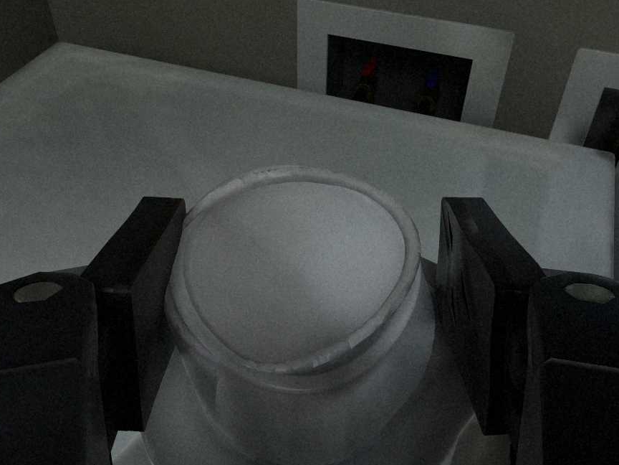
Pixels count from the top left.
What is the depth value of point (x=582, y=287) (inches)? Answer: Around 2.7 in.
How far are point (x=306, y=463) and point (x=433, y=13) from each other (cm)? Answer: Straight line: 75.2 cm.
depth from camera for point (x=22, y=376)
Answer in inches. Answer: Looks like 1.8 in.
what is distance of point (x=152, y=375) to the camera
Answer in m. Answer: The camera is 0.088 m from point (x=152, y=375).
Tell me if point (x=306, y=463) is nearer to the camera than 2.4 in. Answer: no
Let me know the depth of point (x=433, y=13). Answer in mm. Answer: Roughly 772 mm.
